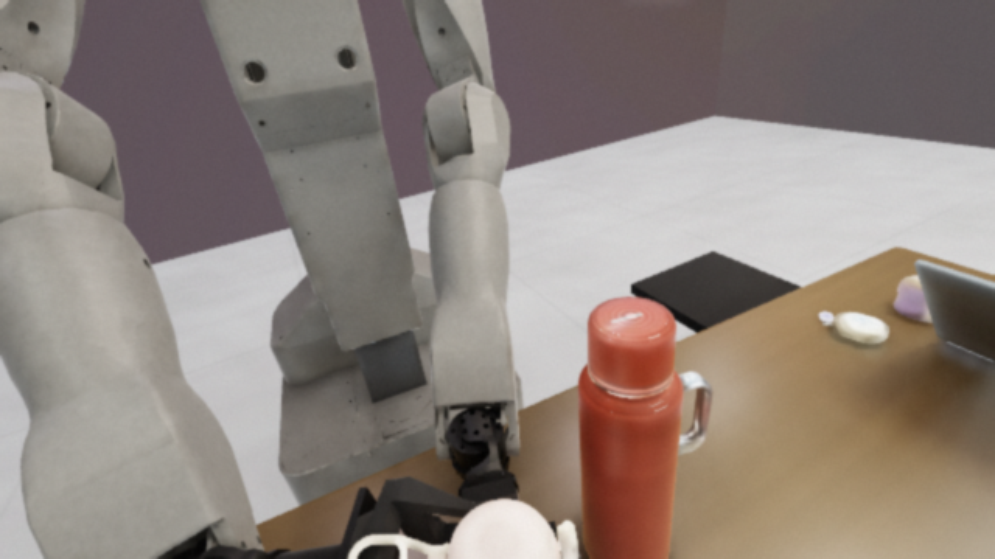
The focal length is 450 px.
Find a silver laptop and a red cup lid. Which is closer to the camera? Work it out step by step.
Silver laptop: at (964, 328), depth: about 57.4 cm
Red cup lid: at (628, 340), depth: about 30.4 cm
Comparison: 30.4 < 57.4
Answer: red cup lid
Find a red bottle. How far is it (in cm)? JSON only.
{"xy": [613, 516], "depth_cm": 38.3}
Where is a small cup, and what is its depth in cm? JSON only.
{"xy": [902, 306], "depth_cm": 70.3}
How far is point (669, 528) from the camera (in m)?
0.407
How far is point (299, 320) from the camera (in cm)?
101.4
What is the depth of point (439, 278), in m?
0.549
